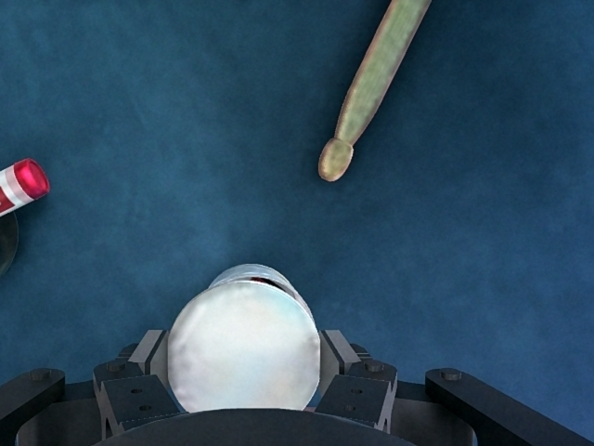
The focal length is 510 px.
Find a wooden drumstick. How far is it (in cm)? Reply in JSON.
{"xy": [355, 102], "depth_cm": 23.4}
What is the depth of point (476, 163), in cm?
25.1
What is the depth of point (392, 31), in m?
0.230
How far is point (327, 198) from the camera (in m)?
0.252
